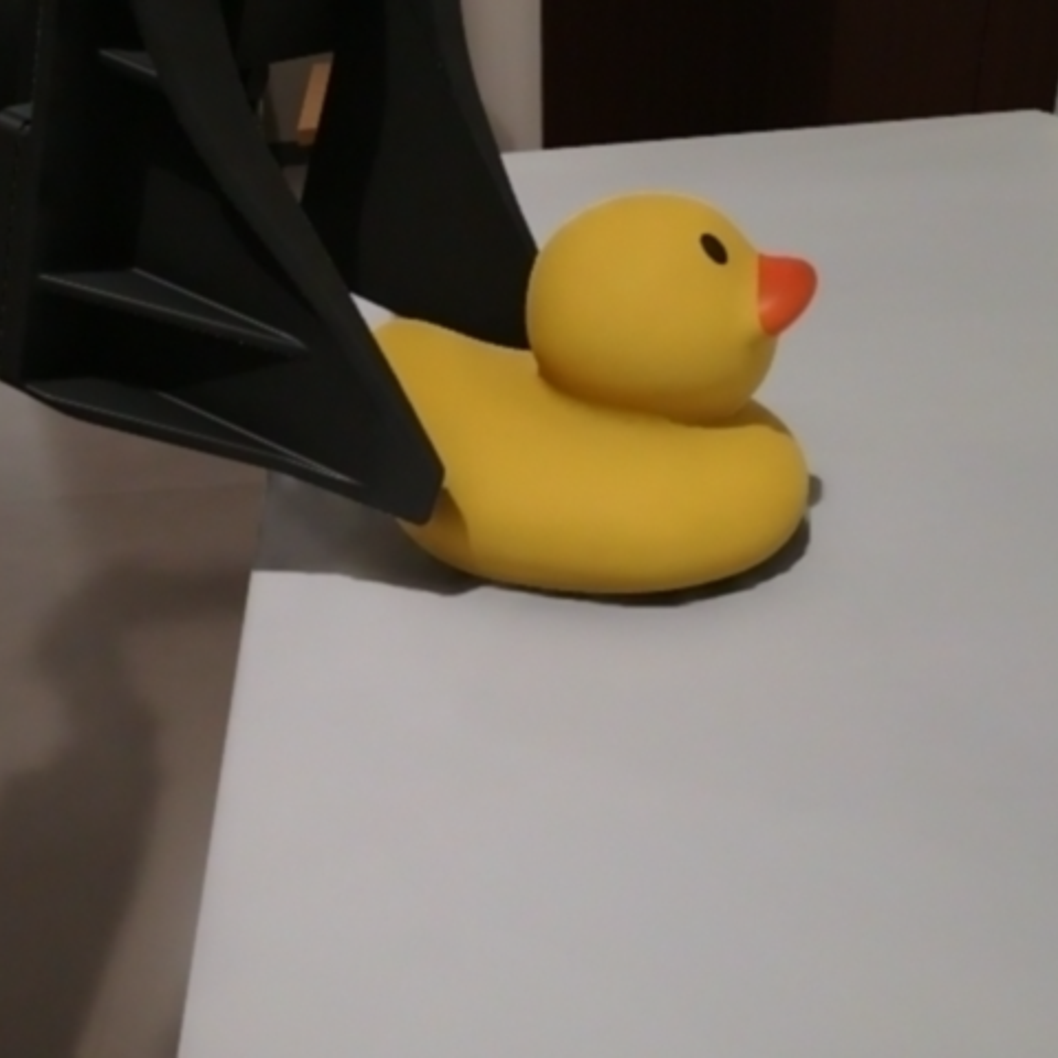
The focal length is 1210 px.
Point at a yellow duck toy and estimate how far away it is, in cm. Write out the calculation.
Position in the image: (631, 382)
Opposite edges: (595, 205), (595, 592)
Span in pixels = 592 − 205 = 387 px
Physical span ≈ 7.1 cm
Depth = focal length × physical span ÷ span in pixels = 1210 × 7.1 ÷ 387 = 22.2 cm
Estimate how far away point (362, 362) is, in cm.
20.6
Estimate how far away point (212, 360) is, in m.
0.220
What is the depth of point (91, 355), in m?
0.231
